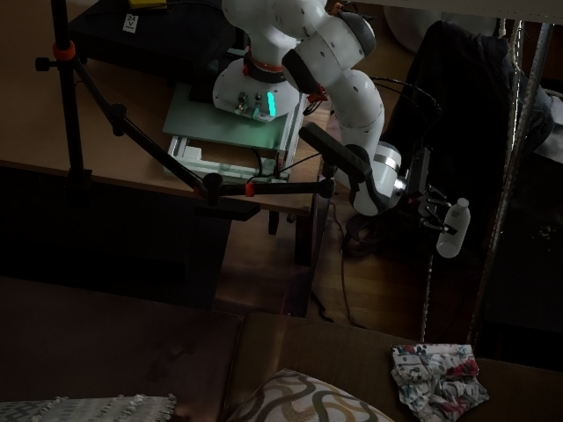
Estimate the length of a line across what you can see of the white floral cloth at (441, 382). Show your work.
Physical span ≈ 20.2 cm
Edges: (396, 382), (478, 382)
Span in pixels = 478 − 396 = 82 px
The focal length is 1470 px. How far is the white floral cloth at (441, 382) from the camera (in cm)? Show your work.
Depth = focal length × physical span ÷ span in pixels = 1470 × 20.2 ÷ 82 = 362.1 cm
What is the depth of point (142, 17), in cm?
383.5
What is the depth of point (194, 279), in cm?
423.2
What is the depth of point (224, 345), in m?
3.716
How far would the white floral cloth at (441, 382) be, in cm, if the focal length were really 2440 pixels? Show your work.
Depth = focal length × physical span ÷ span in pixels = 2440 × 20.2 ÷ 82 = 601.1 cm
